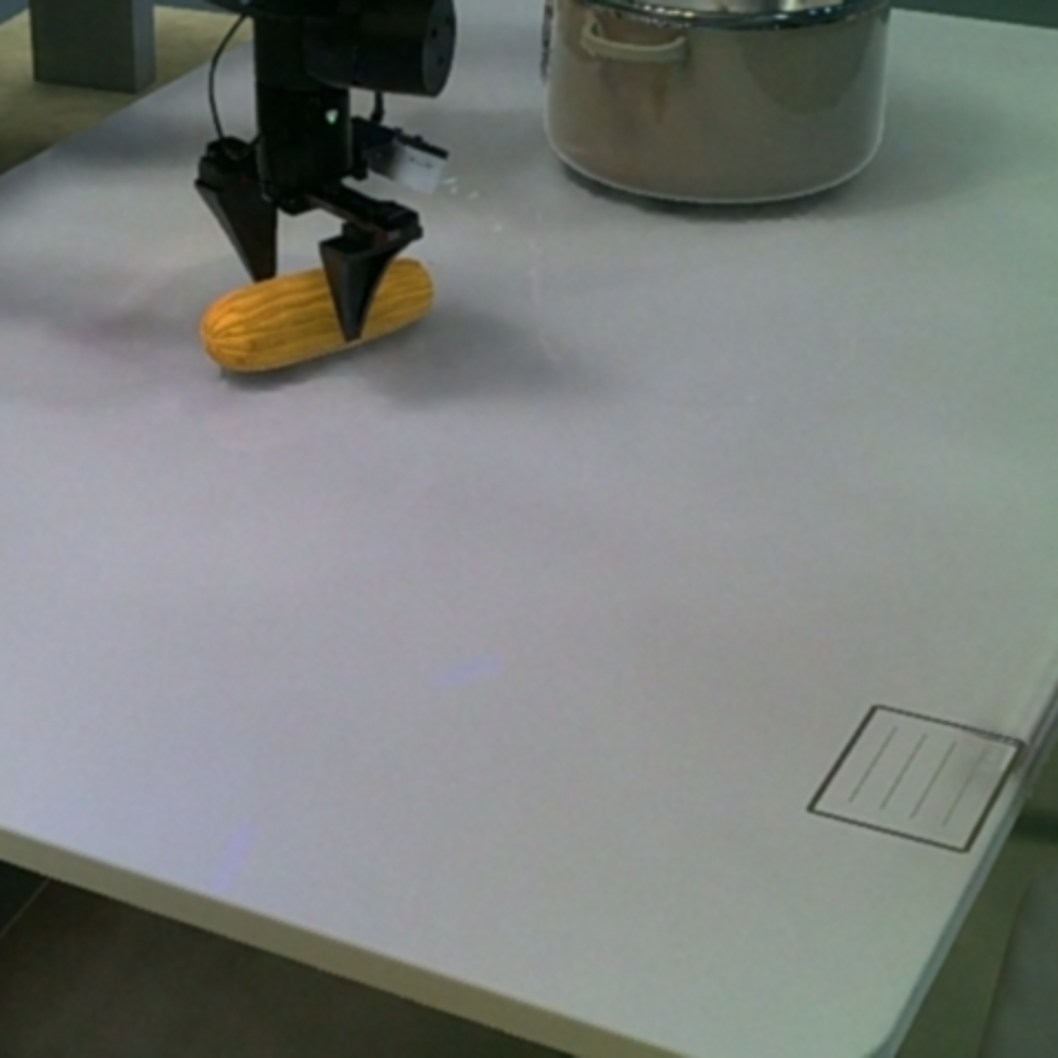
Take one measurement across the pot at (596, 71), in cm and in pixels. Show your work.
Real size ~ 24.2 cm
Edge pixels: (544, 101), (886, 101)
Apparent size = 886 - 544 = 342 px
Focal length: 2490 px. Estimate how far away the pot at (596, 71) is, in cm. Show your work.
Depth = focal length * real size / apparent size = 2490 * 24.2 / 342 = 176.2 cm
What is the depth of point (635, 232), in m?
1.747
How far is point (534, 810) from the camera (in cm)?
112.7
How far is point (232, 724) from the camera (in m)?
1.196
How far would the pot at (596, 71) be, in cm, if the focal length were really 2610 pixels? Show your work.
Depth = focal length * real size / apparent size = 2610 * 24.2 / 342 = 184.7 cm
